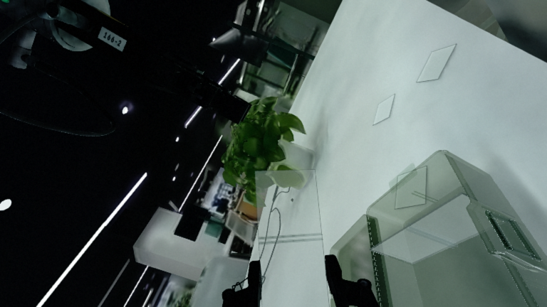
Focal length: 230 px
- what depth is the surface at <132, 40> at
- roughly 17.1 cm
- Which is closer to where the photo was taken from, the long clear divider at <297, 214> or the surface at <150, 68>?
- the surface at <150, 68>
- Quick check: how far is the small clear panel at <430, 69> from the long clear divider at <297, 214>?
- roughly 31.4 cm
